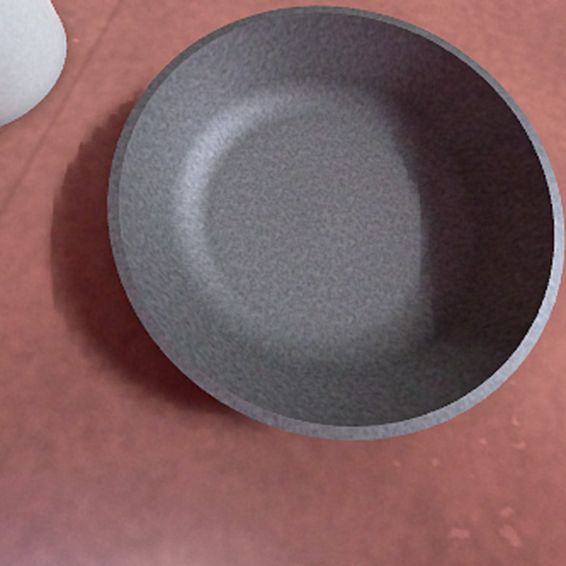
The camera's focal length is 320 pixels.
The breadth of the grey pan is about three hundred eleven millimetres.
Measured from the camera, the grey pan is two hundred sixty-seven millimetres away.
